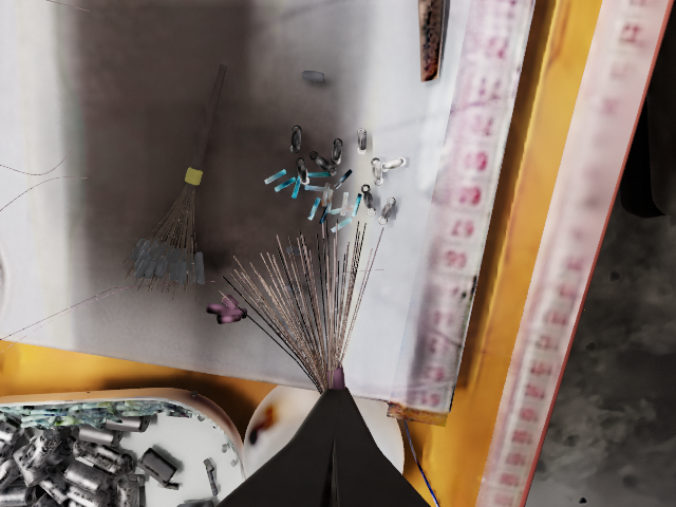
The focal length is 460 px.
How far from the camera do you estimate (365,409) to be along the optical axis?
163mm

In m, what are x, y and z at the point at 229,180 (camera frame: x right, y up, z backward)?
(-0.034, 0.023, -0.145)

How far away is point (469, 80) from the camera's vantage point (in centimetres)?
12.8

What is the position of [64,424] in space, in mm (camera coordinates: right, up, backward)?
(-109, -68, -186)

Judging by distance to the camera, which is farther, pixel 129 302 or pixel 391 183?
pixel 129 302

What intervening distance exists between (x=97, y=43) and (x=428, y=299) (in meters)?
0.126

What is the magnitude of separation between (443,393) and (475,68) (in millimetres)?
102

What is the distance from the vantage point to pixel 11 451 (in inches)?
7.76

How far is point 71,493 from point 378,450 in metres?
0.177

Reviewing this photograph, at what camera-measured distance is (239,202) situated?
5.76 inches

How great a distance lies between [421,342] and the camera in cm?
15.2

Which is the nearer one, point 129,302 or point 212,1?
point 212,1

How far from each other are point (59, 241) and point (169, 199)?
0.143ft

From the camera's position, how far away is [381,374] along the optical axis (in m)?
0.157

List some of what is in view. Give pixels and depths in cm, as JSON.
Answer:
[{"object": "small blue rod", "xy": [356, 207], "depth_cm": 13.9}]

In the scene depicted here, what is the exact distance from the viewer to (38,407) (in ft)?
0.633

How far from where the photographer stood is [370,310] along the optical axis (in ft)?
0.496
